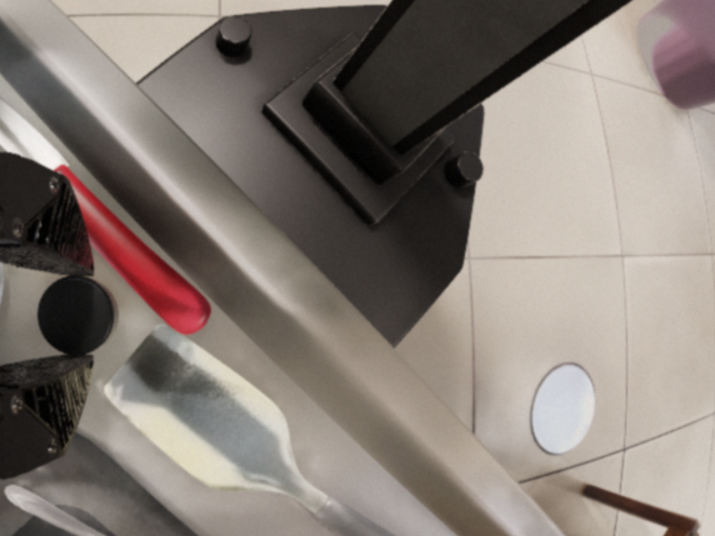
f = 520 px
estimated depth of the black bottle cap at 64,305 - 7 inches
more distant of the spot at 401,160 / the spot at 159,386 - The spot at 401,160
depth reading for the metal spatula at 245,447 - 8 inches
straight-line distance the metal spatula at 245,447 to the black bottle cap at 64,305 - 4 inches
